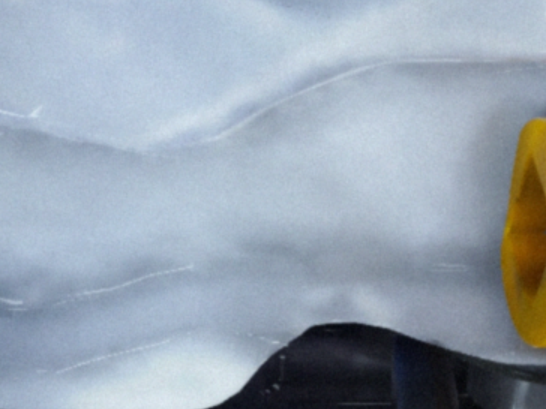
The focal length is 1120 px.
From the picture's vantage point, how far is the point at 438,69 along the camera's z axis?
0.141 metres

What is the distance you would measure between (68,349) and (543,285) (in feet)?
0.218

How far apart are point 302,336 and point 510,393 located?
0.113 feet

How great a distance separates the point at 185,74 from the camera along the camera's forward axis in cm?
13.3

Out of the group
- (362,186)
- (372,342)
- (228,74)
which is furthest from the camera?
(372,342)

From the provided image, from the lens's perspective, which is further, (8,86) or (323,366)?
(323,366)

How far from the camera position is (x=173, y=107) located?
135 mm

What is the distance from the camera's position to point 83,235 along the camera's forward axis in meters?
0.159

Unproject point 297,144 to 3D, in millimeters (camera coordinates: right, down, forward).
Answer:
(3, -8, 149)

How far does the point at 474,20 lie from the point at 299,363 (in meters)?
0.070

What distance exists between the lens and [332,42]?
0.426ft

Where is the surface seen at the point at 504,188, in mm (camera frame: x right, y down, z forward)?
(31, -2, 150)

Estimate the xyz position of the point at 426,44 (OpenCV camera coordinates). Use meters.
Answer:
(0.018, -0.019, 0.130)

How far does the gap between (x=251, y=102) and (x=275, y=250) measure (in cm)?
3.1

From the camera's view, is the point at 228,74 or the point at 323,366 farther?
the point at 323,366

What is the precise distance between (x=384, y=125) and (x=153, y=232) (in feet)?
0.120

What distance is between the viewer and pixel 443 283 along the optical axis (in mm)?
156

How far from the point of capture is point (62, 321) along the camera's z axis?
0.162 m

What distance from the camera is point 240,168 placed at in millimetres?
152

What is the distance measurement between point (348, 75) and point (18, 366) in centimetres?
6.2

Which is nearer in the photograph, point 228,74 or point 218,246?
point 228,74

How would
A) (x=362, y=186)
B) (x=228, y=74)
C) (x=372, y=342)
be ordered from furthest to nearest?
(x=372, y=342)
(x=362, y=186)
(x=228, y=74)

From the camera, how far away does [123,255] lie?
16.1 centimetres
